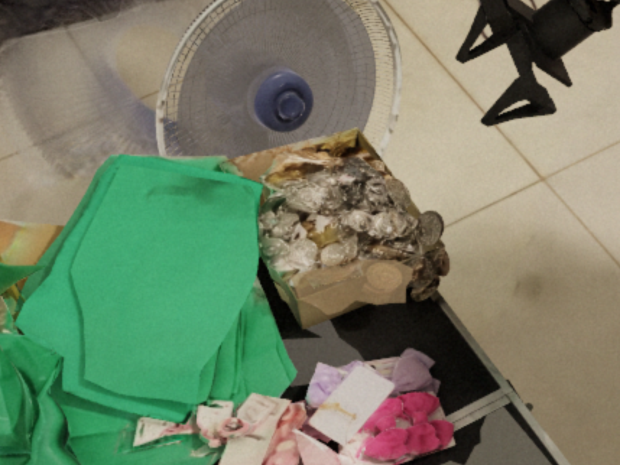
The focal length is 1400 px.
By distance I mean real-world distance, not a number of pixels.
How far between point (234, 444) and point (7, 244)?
42.0cm

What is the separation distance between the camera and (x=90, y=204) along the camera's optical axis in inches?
65.69

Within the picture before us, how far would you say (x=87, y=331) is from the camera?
1558 mm

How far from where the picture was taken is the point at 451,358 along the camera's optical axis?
156.3 centimetres

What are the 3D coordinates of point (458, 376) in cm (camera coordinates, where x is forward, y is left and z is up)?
(154.8, -16.5, -16.0)

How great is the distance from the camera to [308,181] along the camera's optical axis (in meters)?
1.611

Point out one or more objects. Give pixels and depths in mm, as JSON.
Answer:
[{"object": "green bags", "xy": [169, 249], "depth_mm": 1590}]

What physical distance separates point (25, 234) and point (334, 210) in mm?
395

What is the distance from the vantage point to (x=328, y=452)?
1.454 metres

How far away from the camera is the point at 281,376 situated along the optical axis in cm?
155.6

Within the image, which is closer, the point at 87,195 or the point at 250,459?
the point at 250,459

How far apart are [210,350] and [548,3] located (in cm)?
52.3

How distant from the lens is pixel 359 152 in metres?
1.693

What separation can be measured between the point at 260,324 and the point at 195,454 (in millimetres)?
171

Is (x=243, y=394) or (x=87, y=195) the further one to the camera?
(x=87, y=195)

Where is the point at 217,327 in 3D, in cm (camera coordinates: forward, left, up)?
(153.7, 10.1, -10.3)

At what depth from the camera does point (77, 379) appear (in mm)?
1548

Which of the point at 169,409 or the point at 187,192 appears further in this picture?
the point at 187,192
